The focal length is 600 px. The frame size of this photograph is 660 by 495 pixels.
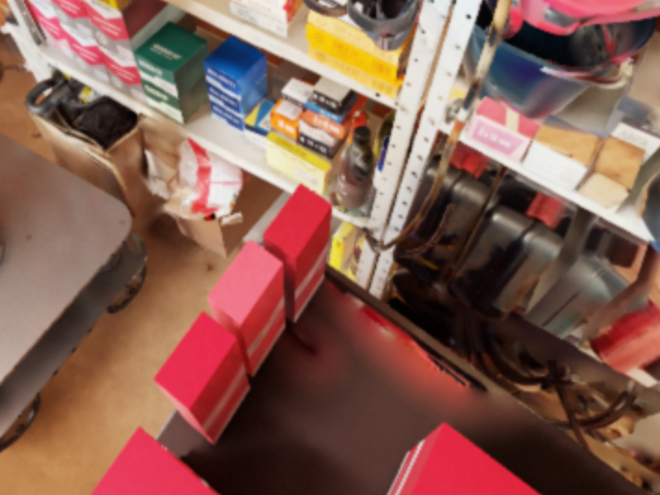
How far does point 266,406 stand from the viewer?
0.706 meters

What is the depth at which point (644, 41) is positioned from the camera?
2.346ft

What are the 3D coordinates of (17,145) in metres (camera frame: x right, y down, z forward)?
(-0.740, -0.243, 1.429)

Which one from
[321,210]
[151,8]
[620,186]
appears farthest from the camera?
[151,8]

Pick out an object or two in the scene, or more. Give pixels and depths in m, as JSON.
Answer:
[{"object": "dark bottle", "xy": [353, 164], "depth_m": 1.092}, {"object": "red box", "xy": [299, 221], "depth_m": 0.600}, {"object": "yellow box", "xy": [279, 152], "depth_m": 1.207}]

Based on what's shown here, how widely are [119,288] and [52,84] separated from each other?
505 millimetres

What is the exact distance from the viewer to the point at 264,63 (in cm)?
120.4

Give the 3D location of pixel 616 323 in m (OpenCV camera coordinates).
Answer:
(0.473, 0.125, 0.992)

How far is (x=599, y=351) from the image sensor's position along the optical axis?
1085mm

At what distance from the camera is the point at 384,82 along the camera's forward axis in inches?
33.34

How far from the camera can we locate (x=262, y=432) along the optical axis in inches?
27.29

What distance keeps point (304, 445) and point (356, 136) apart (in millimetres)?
552

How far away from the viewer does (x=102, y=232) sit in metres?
1.342

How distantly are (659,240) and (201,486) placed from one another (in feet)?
2.047

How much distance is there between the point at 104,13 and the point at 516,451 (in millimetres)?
1017

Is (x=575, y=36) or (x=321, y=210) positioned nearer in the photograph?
(x=321, y=210)

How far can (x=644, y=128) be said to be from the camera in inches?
29.75

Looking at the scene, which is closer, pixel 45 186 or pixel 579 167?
pixel 579 167
